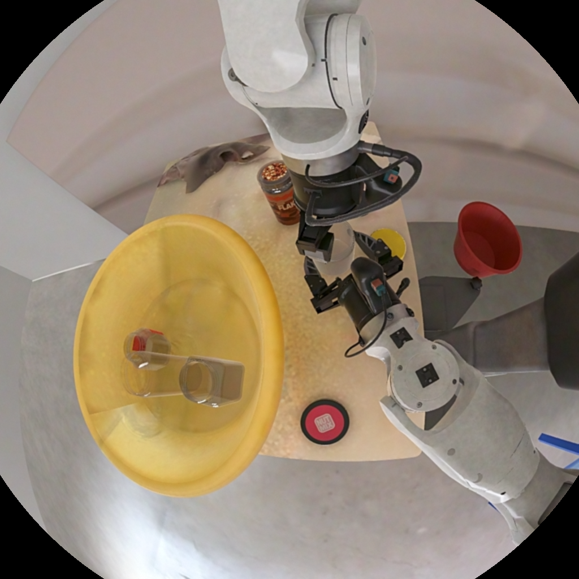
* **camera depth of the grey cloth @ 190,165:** 60.7 centimeters
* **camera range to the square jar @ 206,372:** 39.4 centimeters
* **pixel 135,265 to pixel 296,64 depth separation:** 34.4 centimeters
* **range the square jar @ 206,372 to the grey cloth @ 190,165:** 58.5 centimeters
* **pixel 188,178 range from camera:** 60.6 centimeters
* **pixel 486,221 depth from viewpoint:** 92.2 centimeters
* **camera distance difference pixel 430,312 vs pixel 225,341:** 50.1 centimeters
